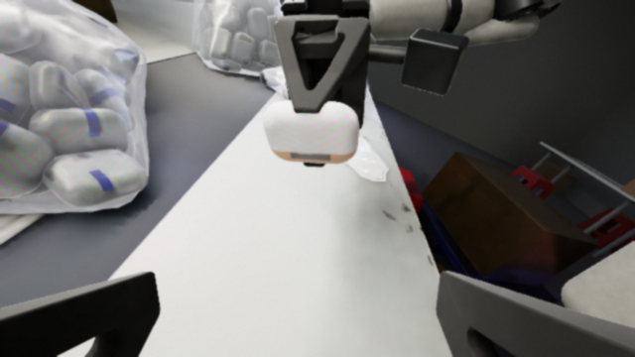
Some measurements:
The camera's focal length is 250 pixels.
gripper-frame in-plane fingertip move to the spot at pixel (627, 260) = 0.260 m right; 0.063 m down
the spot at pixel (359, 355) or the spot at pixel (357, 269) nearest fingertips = The spot at pixel (359, 355)
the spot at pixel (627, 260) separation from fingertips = 0.294 m
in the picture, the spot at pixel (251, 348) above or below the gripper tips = Below
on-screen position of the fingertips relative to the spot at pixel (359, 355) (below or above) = Above
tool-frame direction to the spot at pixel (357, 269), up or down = Down
